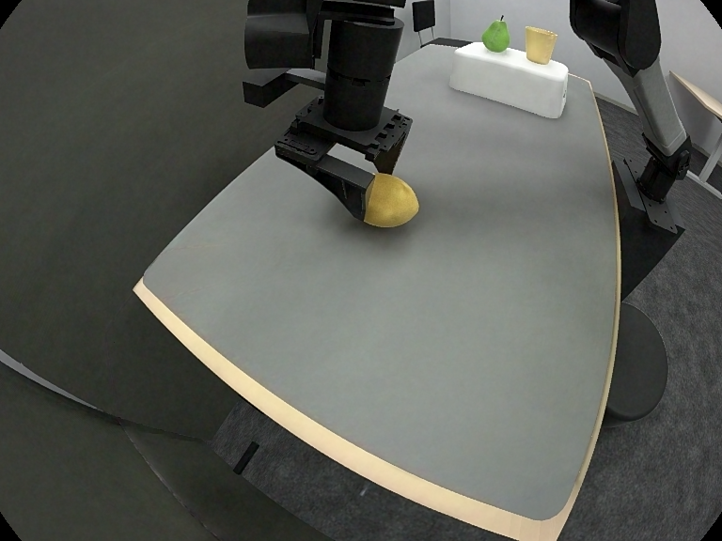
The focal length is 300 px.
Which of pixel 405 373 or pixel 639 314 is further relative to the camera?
pixel 639 314

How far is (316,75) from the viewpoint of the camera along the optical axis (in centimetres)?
24.2

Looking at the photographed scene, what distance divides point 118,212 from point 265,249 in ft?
1.208

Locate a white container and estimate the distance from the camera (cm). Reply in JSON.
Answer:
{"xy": [488, 70], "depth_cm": 50.8}

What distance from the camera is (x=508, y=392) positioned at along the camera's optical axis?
0.762ft

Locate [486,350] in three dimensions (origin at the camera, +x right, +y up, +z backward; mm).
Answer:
(118, -76, -258)

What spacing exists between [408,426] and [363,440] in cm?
4.0

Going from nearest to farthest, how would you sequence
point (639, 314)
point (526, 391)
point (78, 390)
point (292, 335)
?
point (526, 391), point (292, 335), point (78, 390), point (639, 314)

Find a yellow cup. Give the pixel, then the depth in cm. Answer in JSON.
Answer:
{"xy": [541, 38], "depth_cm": 42.0}

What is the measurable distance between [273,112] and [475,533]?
140.1 cm

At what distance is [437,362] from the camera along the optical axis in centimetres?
26.0

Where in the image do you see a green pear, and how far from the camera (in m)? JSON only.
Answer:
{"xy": [494, 36], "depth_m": 0.479}

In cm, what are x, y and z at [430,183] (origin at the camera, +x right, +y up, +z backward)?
(9.7, 12.2, -40.0)

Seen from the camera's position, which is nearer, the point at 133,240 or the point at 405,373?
the point at 405,373

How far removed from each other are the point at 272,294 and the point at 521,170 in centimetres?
40.0

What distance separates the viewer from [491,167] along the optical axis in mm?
409

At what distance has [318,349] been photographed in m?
0.281

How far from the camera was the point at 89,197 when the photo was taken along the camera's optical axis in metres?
0.374

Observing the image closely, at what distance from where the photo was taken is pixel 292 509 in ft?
2.506

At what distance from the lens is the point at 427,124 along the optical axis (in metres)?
0.500
